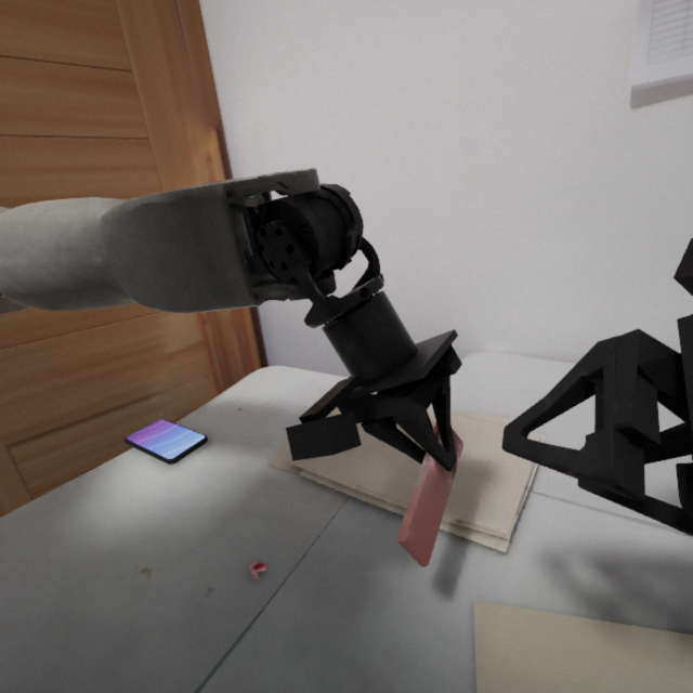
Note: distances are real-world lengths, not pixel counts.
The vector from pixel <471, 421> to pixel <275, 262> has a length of 40 cm.
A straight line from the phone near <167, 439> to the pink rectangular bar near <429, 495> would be 47 cm long.
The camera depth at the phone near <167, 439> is 62 cm.
